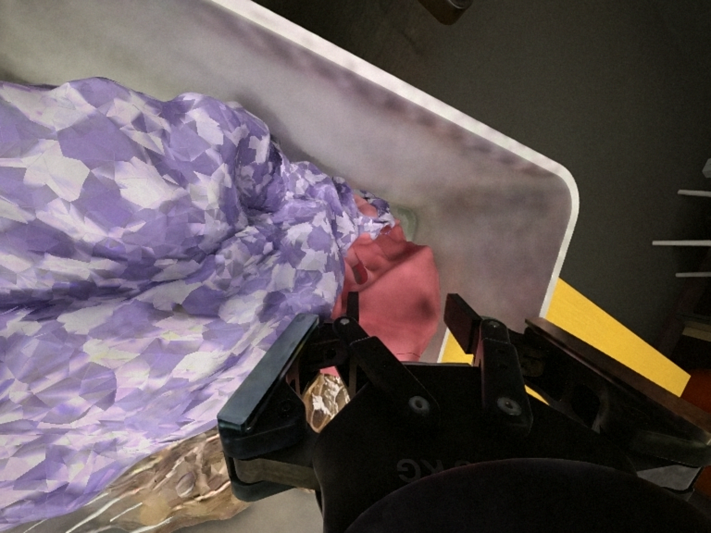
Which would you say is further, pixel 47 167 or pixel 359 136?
pixel 359 136

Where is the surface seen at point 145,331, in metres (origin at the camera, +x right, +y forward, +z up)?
(-0.071, 0.081, -0.022)

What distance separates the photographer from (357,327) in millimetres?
115

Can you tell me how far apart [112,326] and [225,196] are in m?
0.064

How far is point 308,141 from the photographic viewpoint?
16.3cm

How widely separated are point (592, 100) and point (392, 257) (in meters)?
1.896

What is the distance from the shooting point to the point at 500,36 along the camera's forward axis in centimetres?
110.3

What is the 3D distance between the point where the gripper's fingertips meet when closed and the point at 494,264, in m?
0.075

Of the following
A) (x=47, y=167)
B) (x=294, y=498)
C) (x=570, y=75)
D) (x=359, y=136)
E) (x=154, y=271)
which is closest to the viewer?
(x=47, y=167)

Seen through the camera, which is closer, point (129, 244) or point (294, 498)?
point (129, 244)

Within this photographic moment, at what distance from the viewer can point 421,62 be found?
1017 mm

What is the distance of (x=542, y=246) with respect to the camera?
148 mm

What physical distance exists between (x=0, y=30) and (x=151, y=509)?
269 millimetres

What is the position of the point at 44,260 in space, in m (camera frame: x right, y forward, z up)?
(-0.103, 0.080, 0.002)

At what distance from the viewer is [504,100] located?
115.8cm

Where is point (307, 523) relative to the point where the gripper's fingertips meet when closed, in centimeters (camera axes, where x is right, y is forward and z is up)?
(-6.9, 1.2, -17.0)

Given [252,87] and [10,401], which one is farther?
[252,87]

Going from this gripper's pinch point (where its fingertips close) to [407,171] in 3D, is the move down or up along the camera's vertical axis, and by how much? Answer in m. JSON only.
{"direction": "up", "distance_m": 0.094}

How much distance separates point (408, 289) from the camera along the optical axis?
176 mm

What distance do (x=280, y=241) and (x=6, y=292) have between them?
9.6 centimetres

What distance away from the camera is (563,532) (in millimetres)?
29

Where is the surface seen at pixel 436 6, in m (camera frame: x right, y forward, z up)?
(0.063, 0.187, 0.203)

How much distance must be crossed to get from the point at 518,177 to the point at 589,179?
183.7 cm

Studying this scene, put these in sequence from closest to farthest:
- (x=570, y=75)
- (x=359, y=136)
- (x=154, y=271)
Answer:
(x=154, y=271), (x=359, y=136), (x=570, y=75)

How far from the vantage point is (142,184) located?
87mm

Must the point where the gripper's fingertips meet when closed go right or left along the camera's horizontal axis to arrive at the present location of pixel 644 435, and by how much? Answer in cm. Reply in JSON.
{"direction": "right", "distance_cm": 4.8}

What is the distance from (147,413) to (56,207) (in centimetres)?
8.3
